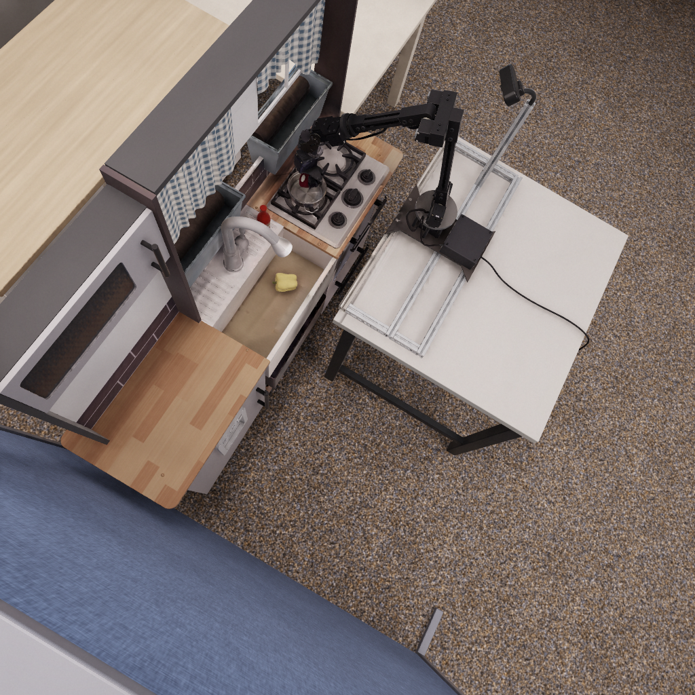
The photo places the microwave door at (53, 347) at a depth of 0.73 m.
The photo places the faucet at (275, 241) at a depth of 1.12 m.
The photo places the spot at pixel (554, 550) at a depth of 1.73 m.
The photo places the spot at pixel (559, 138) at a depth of 2.24 m.
